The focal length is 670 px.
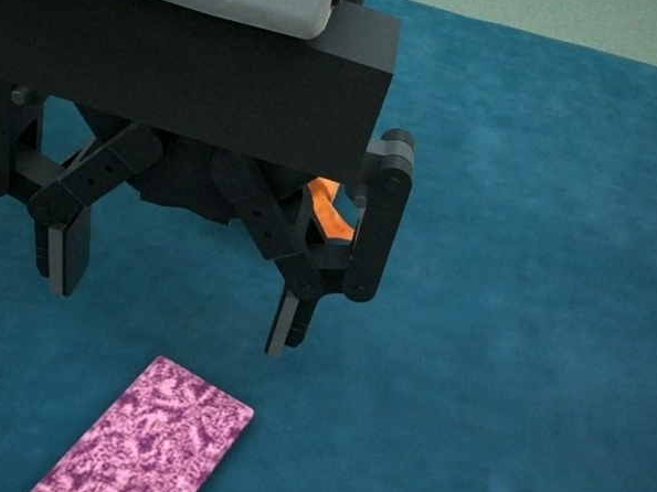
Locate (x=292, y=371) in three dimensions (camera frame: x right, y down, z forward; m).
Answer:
(-0.019, 0.065, 0.350)

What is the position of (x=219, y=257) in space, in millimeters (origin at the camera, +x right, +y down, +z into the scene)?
(-64, 7, 396)

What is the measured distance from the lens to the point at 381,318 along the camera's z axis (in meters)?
0.384

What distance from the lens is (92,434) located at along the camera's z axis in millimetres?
304

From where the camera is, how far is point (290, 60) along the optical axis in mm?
116

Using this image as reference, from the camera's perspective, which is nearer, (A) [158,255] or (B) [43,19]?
(B) [43,19]

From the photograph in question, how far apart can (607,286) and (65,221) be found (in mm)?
335

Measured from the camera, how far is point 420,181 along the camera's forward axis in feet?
1.558

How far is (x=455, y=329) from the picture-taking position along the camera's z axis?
0.387m

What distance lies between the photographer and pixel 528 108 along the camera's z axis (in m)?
0.565

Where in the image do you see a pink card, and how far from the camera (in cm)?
(126, 469), 29.5 cm

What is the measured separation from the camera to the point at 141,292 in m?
0.370

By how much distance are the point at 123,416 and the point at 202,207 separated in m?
0.137

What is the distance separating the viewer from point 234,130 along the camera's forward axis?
0.127 meters

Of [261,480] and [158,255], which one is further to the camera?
[158,255]

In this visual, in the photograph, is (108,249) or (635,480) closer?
(635,480)

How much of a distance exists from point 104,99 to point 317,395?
24.3cm

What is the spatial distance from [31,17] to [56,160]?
336mm
